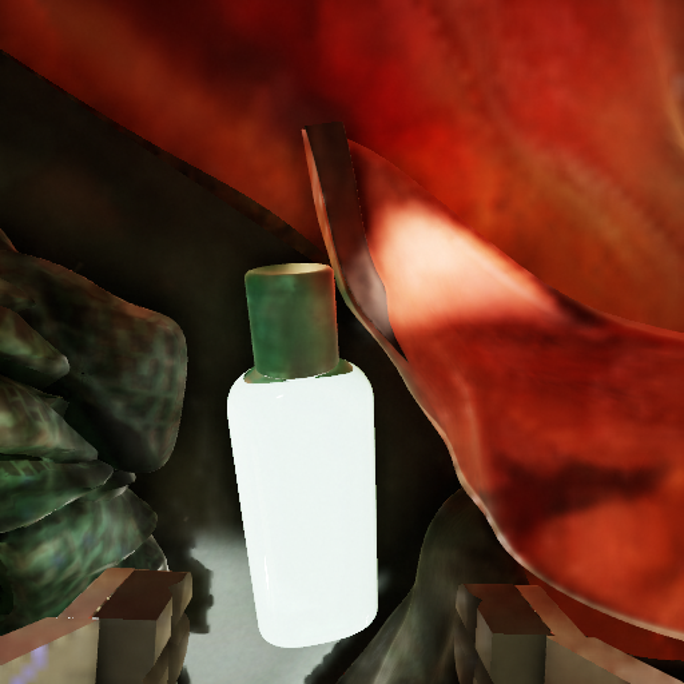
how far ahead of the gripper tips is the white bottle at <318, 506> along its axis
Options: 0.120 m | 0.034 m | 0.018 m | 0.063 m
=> 0.034 m
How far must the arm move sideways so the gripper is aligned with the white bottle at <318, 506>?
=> 0.002 m to the left.
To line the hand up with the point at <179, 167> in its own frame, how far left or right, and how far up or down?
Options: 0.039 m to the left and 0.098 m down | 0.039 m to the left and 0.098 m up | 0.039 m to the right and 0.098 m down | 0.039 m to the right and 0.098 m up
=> 0.039 m to the left and 0.098 m up
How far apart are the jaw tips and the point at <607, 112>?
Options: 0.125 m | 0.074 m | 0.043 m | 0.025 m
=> 0.125 m
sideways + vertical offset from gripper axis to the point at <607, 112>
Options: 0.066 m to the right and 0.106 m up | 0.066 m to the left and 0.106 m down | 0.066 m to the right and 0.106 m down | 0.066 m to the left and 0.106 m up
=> 0.066 m to the right and 0.106 m up
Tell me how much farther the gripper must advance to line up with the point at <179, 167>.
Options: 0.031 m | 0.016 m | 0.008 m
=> 0.031 m
